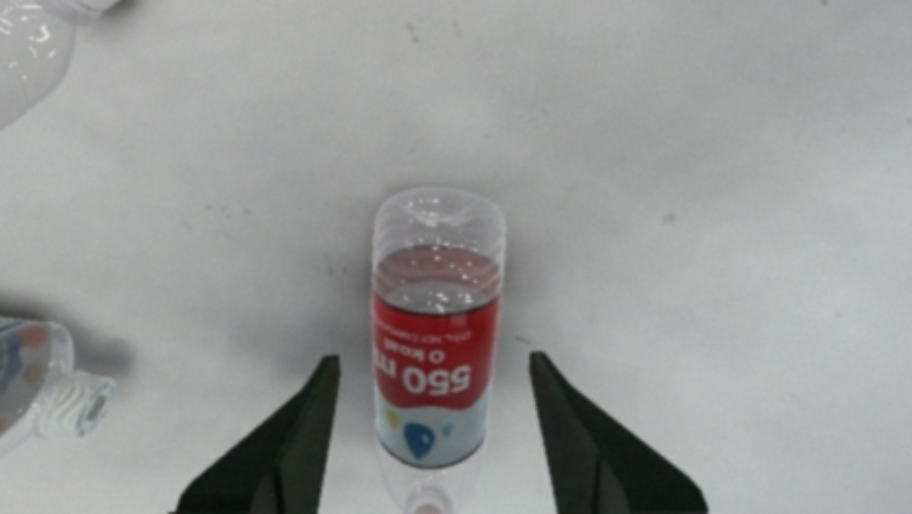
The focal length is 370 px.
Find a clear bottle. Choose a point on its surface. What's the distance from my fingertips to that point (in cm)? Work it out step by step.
Where the fingertips would meet: pixel (437, 383), depth ≈ 17.6 cm
Clear bottle: pixel (426, 436), depth ≈ 17.3 cm
Forward = object depth - fingertip depth = 17.3 - 17.6 = -0.3 cm
Right of the fingertips ≈ -0.5 cm
Down from the fingertips ≈ 2.4 cm
Distance = √(forward² + right² + down²) = √((-0.3)² + (-0.5)² + 2.4²) = 2.5 cm
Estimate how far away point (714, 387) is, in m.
0.253
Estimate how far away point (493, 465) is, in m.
0.275
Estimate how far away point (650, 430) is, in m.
0.266
